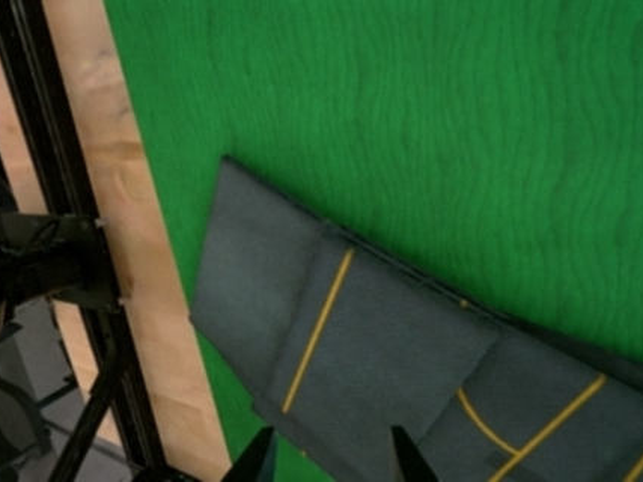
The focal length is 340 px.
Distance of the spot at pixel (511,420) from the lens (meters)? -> 0.145
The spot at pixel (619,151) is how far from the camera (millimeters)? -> 116
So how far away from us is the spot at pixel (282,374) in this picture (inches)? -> 7.4
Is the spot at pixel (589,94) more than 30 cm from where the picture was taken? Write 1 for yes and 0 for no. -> 0
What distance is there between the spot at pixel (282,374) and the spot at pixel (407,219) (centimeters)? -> 10.9
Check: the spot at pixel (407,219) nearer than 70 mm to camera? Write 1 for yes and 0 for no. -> 0
